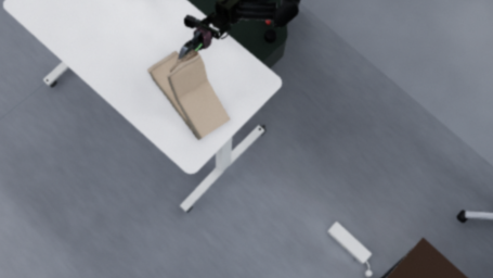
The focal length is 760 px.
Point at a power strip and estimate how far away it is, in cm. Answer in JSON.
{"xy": [349, 241], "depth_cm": 390.5}
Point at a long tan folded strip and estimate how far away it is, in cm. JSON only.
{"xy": [197, 115], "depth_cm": 324.3}
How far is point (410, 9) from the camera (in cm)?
453.5
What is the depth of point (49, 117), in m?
4.080
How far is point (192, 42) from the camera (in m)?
3.131
